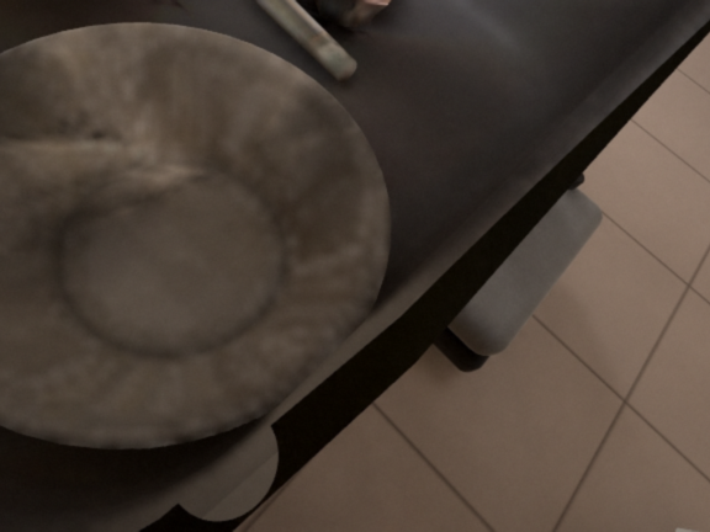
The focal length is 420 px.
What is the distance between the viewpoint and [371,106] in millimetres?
209

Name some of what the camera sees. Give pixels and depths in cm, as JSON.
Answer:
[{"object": "utensil handle", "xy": [295, 28], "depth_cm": 20.4}, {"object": "round dish", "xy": [139, 173], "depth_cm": 15.2}]

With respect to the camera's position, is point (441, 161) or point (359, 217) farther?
point (441, 161)

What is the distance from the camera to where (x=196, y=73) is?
144 millimetres

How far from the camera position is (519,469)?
888 millimetres

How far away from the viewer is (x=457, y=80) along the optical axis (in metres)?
0.234

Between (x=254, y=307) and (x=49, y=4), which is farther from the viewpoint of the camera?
(x=49, y=4)

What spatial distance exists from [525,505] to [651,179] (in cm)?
107.0

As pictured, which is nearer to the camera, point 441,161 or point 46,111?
point 46,111

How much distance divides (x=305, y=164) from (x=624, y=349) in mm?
1172

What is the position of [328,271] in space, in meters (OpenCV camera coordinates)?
(-0.009, 0.002, 0.134)

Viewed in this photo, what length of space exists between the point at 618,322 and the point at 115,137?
48.55 inches

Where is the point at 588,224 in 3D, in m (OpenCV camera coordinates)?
(0.485, -0.087, 0.938)

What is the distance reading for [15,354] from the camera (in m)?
0.098

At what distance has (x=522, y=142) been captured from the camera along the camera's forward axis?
212mm

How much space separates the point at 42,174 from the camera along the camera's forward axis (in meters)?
0.129

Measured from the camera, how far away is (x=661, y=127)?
151.7 centimetres

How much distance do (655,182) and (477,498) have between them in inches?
44.02
